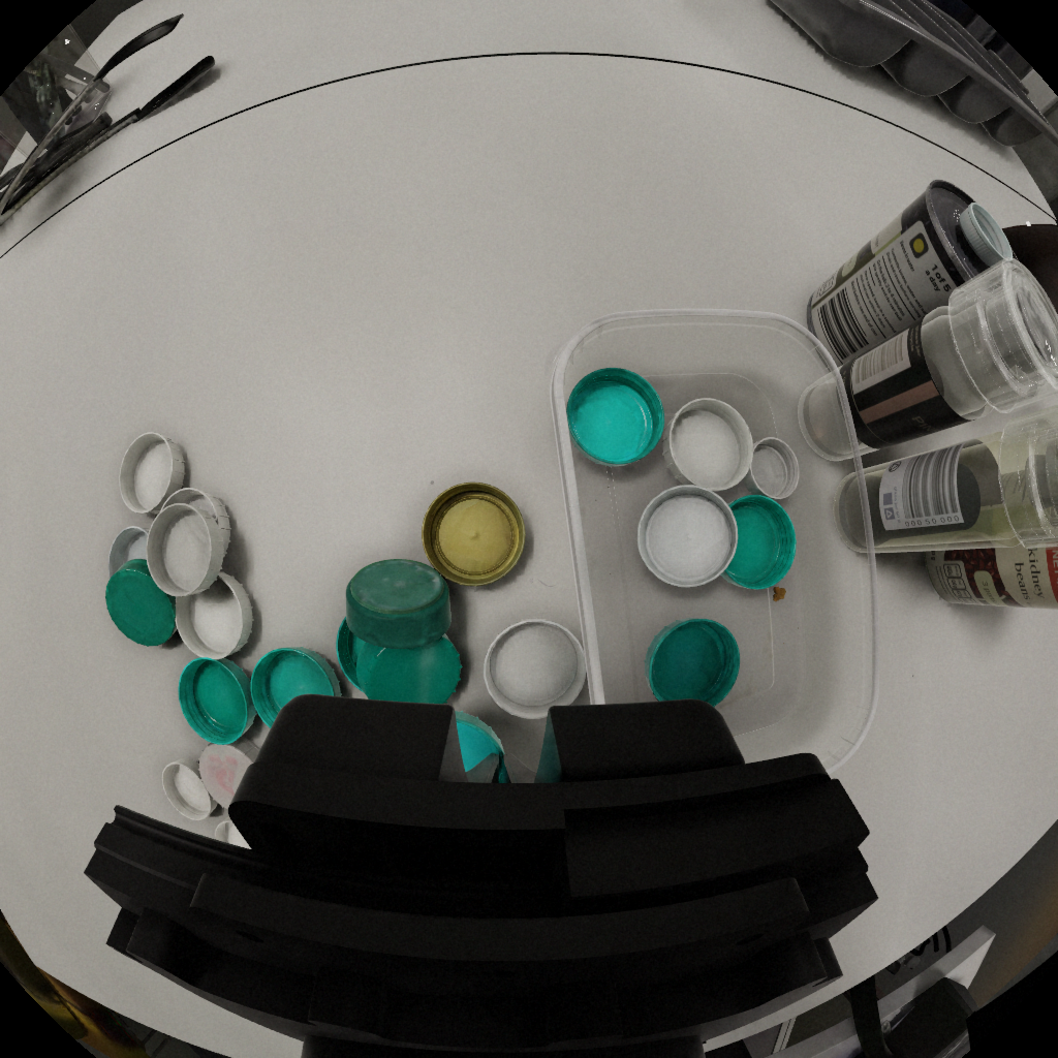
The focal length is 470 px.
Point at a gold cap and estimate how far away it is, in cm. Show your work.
Location: (486, 527)
Opposite edges: (421, 534), (525, 534)
Size in pixels = 525 - 421 = 104 px
Physical size ~ 4.1 cm
Depth = focal length * physical size / size in pixels = 470 * 4.1 / 104 = 18.5 cm
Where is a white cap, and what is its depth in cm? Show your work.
Location: (546, 651)
Opposite edges: (488, 692), (579, 643)
Size in pixels = sqrt((579 - 488)**2 + (692 - 643)**2) = 103 px
Physical size ~ 4.1 cm
Depth = focal length * physical size / size in pixels = 470 * 4.1 / 103 = 18.7 cm
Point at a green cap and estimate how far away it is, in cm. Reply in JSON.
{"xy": [620, 428], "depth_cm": 19.4}
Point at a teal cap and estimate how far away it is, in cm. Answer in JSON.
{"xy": [698, 673], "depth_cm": 18.9}
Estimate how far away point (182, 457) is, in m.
0.186
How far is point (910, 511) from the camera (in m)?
0.146
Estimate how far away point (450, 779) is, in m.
0.045
